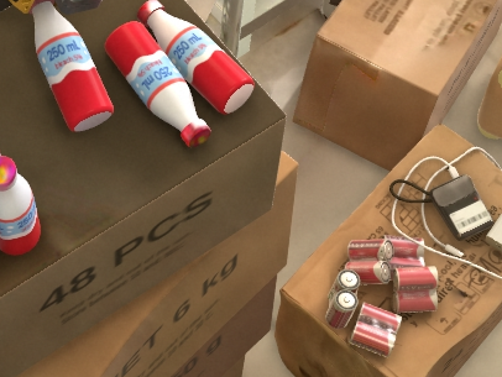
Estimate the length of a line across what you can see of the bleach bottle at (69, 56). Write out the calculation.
True size ≈ 4.6 cm
Edge pixels: (42, 69), (86, 49)
Size in pixels = √((86 − 42)² + (69 − 49)²) = 48 px
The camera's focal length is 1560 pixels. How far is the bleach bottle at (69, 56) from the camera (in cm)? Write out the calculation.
Depth = focal length × true size ÷ size in pixels = 1560 × 4.6 ÷ 48 = 149.5 cm
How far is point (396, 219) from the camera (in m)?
2.312
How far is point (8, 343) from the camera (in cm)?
149.9
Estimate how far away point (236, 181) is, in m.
1.562
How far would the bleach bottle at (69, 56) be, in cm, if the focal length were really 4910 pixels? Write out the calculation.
Depth = focal length × true size ÷ size in pixels = 4910 × 4.6 ÷ 48 = 470.5 cm
